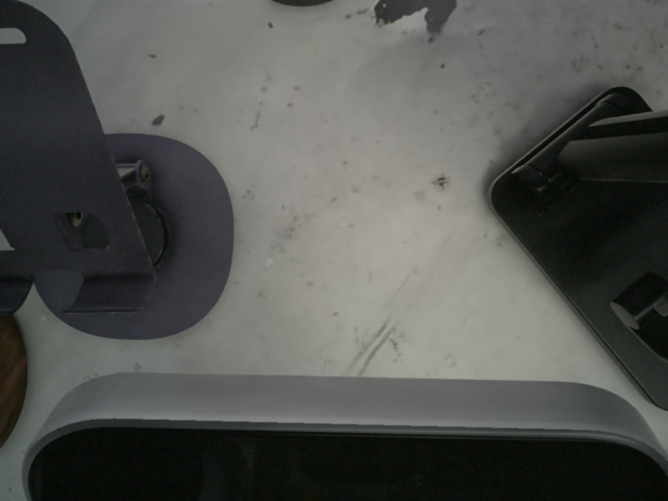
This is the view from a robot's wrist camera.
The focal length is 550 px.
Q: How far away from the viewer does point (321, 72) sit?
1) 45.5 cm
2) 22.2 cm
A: 2
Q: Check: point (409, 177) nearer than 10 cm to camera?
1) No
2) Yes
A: 1
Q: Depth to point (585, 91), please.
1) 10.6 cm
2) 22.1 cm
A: 2
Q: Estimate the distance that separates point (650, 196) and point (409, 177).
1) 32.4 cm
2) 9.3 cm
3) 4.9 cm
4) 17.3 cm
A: 2
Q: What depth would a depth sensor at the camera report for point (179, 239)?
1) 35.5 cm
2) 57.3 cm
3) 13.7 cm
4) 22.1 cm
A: 4
